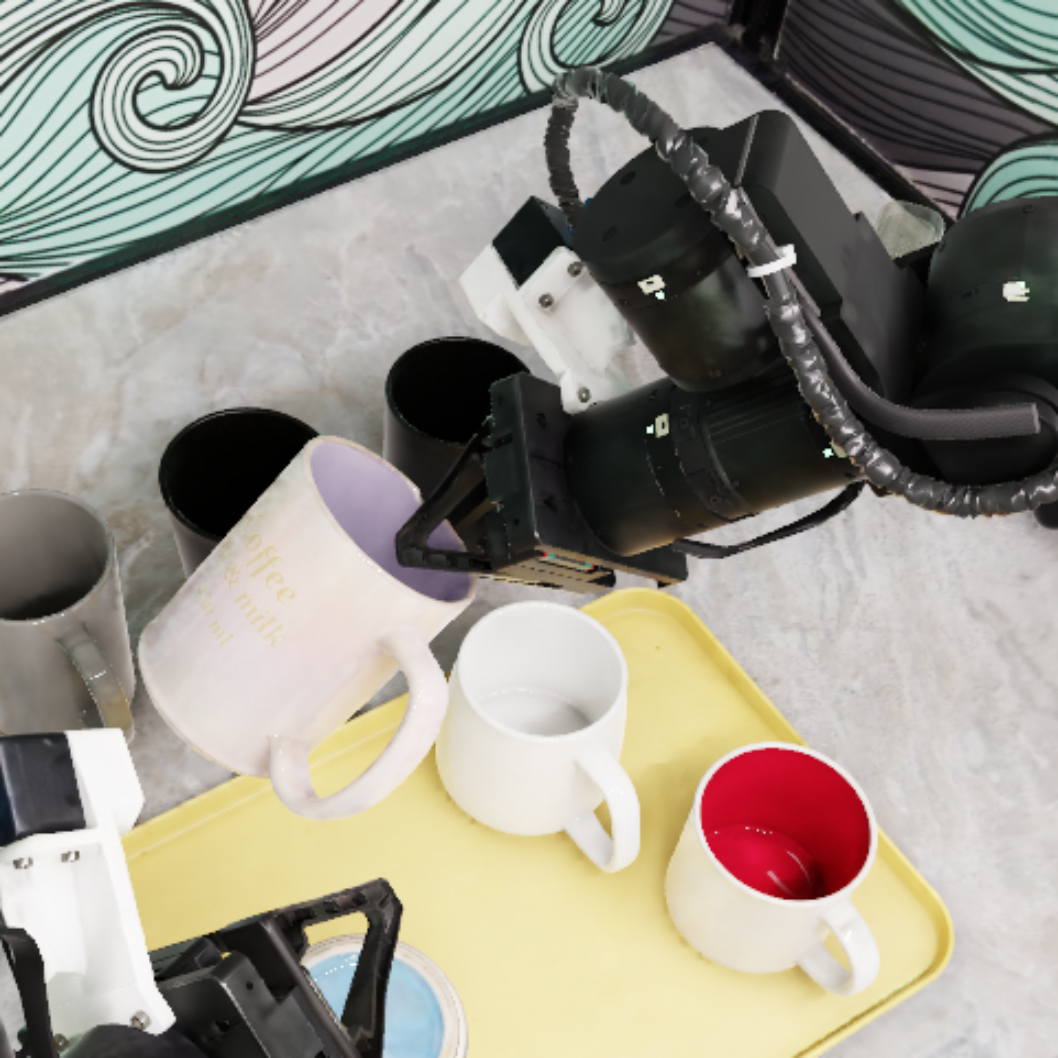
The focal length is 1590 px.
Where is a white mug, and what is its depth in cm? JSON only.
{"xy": [553, 678], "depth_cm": 83.0}
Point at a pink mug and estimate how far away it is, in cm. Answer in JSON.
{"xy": [291, 599], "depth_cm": 58.9}
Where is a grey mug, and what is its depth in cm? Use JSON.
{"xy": [49, 638], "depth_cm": 73.4}
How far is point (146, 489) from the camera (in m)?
0.914
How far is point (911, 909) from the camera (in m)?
0.796
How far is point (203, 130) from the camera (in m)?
1.021
